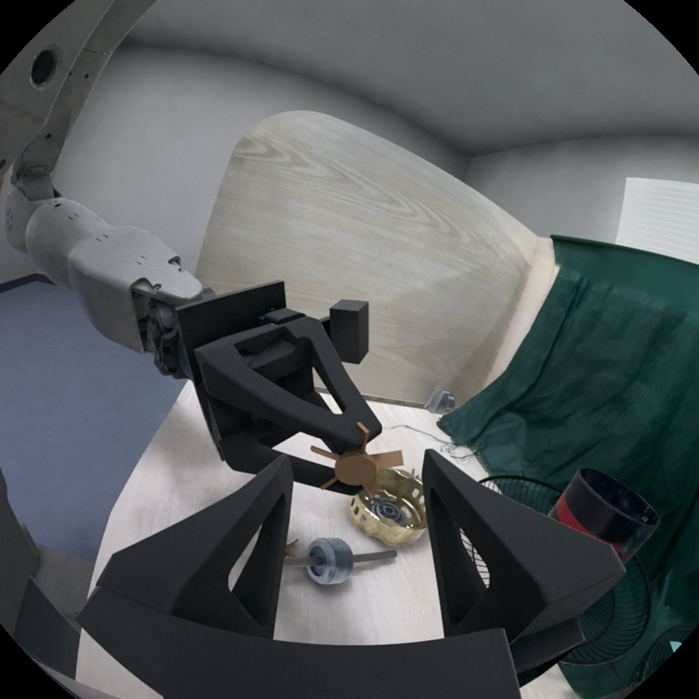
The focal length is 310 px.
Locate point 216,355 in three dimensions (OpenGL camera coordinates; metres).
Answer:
(-0.058, -0.003, -0.125)

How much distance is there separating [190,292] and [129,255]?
0.088 meters

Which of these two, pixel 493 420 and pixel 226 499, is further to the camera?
pixel 493 420

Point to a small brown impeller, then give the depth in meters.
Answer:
(348,473), 0.110 meters

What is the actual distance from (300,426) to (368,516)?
188 millimetres

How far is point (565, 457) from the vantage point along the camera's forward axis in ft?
1.331

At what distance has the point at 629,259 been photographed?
35.3 centimetres

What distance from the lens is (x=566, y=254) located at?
49.3 cm

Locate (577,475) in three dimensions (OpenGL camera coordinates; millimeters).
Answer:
(224, -123, -224)

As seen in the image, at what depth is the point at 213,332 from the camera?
5.92 inches

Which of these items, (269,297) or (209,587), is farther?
(269,297)

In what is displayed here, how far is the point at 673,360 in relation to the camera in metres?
0.254

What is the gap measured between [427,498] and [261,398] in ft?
0.238

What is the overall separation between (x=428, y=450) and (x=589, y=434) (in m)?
0.471

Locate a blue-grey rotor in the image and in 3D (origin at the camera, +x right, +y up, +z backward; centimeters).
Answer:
(330, 558), at (-1.4, -14.8, -18.1)

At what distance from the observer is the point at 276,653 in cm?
2.6

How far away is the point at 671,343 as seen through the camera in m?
0.259

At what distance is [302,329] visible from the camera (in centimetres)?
15.3

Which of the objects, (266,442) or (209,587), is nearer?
(209,587)
